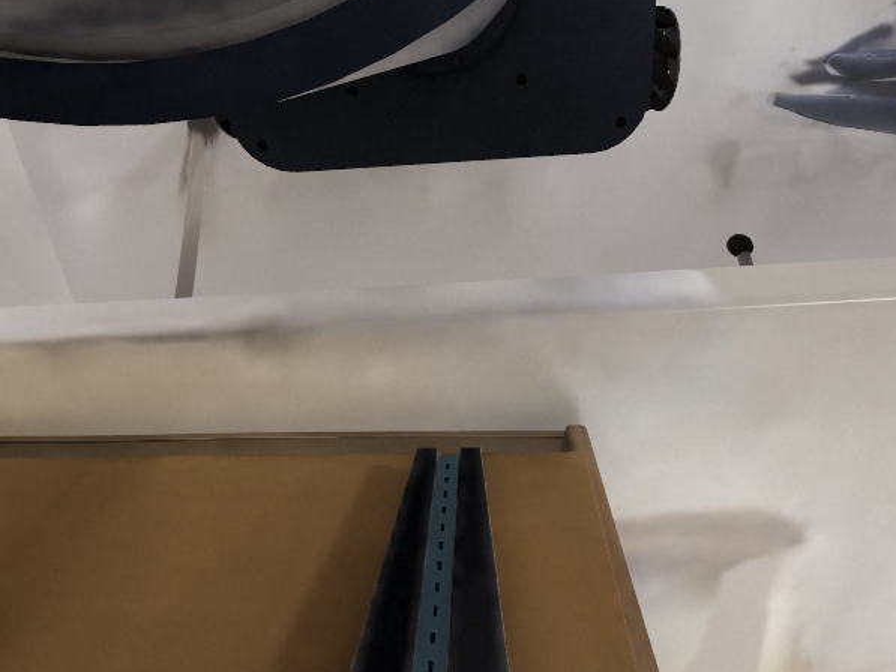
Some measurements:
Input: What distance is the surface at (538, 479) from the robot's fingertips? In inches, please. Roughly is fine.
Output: Approx. 1 inch.
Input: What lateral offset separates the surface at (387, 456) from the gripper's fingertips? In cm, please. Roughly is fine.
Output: 2 centimetres left.
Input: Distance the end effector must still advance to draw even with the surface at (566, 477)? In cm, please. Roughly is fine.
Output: Approx. 2 centimetres.
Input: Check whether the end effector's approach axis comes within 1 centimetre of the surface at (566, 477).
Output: No.
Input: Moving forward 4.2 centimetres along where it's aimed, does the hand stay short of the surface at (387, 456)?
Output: No.
